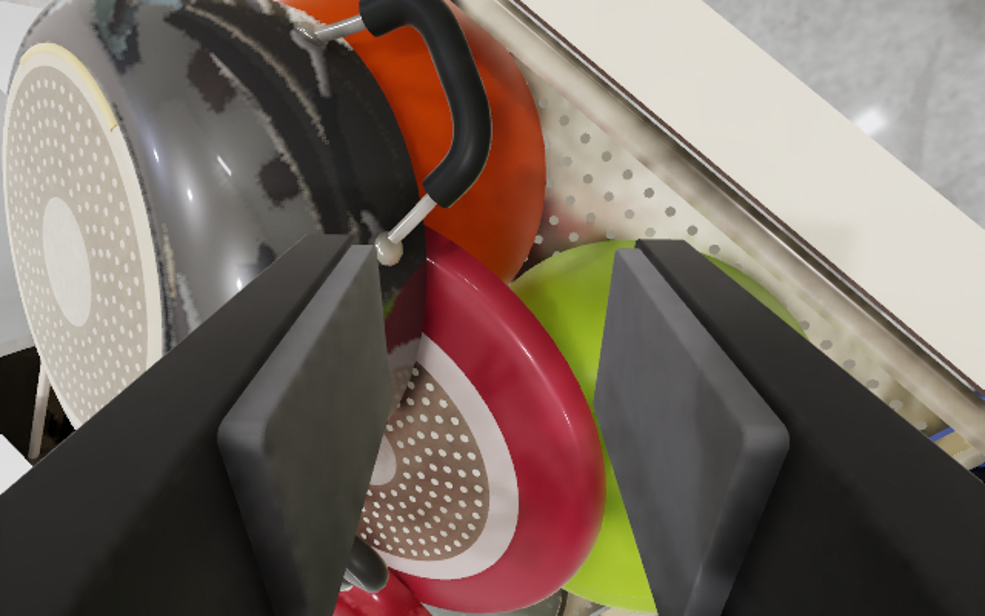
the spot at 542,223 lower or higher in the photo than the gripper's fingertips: Higher.
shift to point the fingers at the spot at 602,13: 1.0 inches to the right, then 1.8 inches up.
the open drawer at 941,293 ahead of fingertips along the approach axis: 1.1 inches.
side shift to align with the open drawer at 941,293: 3.7 inches to the right.
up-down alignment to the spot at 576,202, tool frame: 1.5 inches down.
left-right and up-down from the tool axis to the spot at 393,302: 1.5 inches to the left, then 1.8 inches down.
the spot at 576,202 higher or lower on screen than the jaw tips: Higher.
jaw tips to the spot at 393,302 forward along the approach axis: 4.0 inches.
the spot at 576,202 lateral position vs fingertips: 2.1 inches to the right.
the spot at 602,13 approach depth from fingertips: 2.4 inches.
